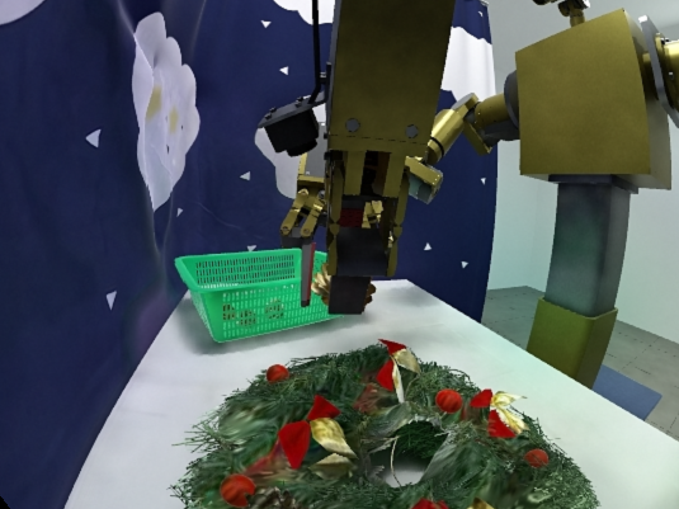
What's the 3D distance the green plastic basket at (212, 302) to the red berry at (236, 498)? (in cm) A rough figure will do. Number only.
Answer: 32
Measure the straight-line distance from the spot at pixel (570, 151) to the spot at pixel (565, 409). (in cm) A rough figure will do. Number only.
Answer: 42
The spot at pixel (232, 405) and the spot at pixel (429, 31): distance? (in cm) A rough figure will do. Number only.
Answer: 29
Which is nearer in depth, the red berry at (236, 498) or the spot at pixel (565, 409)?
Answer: red berry at (236, 498)
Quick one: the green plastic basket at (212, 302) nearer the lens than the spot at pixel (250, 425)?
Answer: no
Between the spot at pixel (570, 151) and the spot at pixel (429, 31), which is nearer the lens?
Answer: spot at pixel (429, 31)
